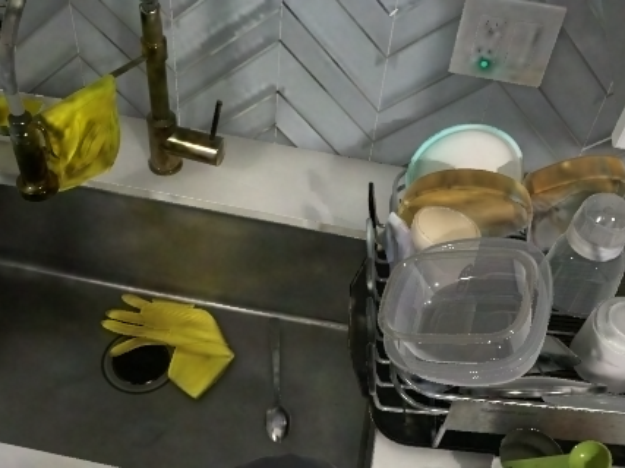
Of the surface at <129, 100> and the clear lunchbox at <486, 285>, the camera is closer to the clear lunchbox at <486, 285>.
The estimated depth of the white cup at <621, 364> from the camera is 818 mm.
The white cup at <621, 364> and the clear lunchbox at <486, 285> sit about 167 mm from each other.
The distance from the steel spoon at <274, 414> to the yellow cloth at <90, 117> is 502 mm.
Given the surface at <378, 28> and the surface at <40, 287>, the farther one from the lens is the surface at <40, 287>.
Weighing the surface at <2, 10> against the yellow cloth at <90, 117> for camera distance, the nearer is the yellow cloth at <90, 117>.
